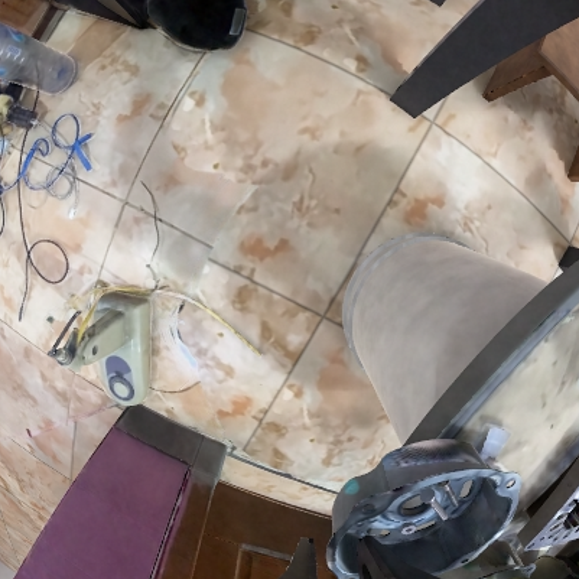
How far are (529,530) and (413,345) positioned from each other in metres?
0.202

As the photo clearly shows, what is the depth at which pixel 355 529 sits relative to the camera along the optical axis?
13.2cm

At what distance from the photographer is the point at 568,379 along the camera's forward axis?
0.363 ft

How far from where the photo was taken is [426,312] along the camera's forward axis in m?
0.310

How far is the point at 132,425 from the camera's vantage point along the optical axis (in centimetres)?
58.3

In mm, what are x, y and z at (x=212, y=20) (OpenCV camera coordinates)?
(-127, -444, 409)

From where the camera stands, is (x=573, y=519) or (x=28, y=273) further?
(x=28, y=273)

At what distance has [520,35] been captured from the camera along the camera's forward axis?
0.590 ft

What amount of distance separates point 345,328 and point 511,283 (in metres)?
0.354

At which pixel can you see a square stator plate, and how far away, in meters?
(539, 529), 0.111 meters

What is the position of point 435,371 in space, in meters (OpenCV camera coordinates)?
(0.121, 0.067, 0.249)

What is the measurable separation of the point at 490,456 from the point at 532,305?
2.89 inches

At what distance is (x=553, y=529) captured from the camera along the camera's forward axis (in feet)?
0.362

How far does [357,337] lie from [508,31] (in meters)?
0.449

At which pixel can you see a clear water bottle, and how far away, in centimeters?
(28, 70), 36.3 centimeters

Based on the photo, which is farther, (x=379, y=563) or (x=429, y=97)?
(x=429, y=97)

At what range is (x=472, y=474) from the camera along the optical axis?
0.301ft

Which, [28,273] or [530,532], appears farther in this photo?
[28,273]

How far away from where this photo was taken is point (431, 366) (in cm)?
25.8
